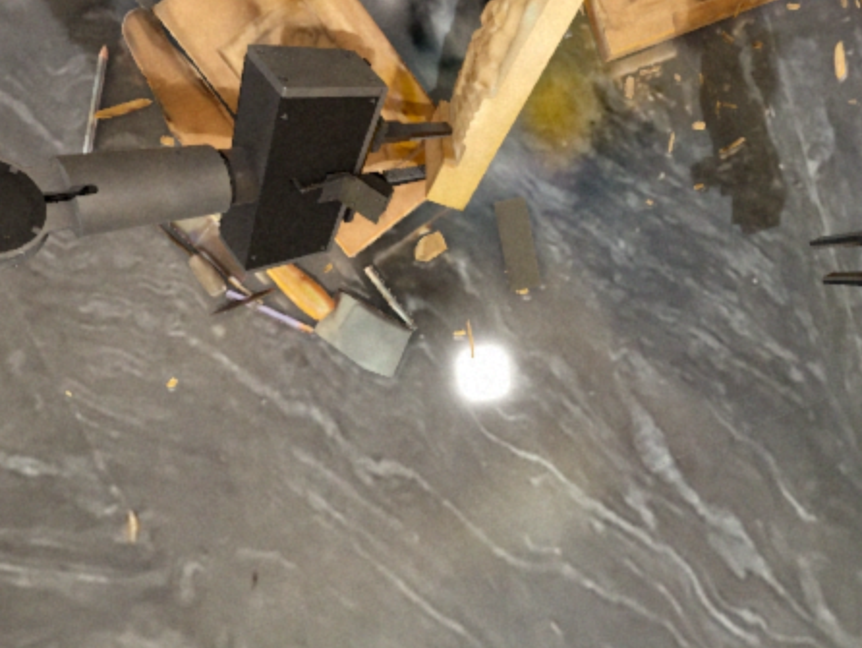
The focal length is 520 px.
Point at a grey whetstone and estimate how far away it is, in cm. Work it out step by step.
Location: (377, 333)
Endpoints: (328, 315), (402, 356)
Apparent size = sqrt((402 - 328)**2 + (356 - 315)**2) = 85 px
Actual size ~ 9.5 cm
Depth = focal length * actual size / apparent size = 520 * 9.5 / 85 = 58.1 cm
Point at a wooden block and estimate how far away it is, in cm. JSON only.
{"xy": [188, 107], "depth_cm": 54.4}
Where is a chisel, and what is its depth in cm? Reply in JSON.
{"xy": [300, 283], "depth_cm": 56.8}
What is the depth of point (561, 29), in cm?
35.9
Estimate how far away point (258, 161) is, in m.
0.335
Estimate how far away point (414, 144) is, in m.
0.556
